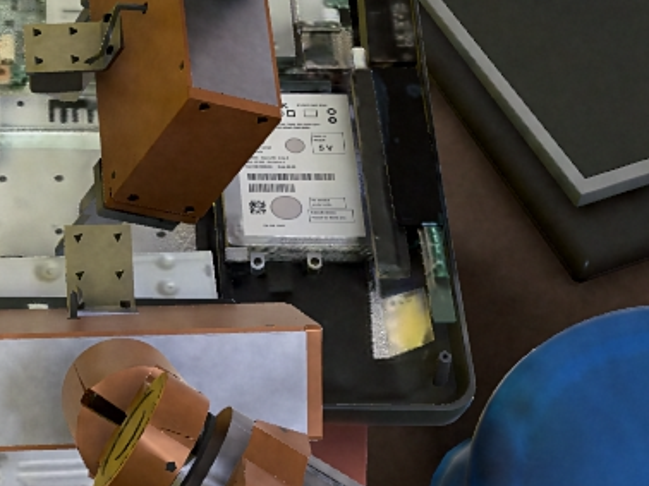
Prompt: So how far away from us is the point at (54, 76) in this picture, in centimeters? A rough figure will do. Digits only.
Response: 110

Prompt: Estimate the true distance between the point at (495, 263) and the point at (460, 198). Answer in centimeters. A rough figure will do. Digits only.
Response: 7

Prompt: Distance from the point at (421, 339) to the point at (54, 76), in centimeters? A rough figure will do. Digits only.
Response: 21

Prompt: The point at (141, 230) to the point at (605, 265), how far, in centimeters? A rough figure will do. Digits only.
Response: 71

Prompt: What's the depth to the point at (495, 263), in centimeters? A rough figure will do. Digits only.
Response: 184

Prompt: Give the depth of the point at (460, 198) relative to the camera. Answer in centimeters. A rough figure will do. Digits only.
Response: 188

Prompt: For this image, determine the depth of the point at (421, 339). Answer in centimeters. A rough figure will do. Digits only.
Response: 114

